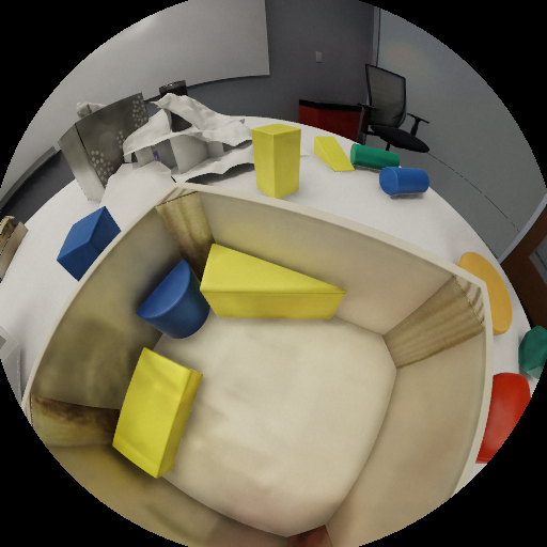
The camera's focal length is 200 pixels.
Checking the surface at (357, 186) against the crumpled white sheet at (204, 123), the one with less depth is the surface at (357, 186).
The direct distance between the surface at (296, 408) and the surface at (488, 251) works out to twenty-six centimetres.
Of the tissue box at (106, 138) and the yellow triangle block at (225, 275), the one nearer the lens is the yellow triangle block.
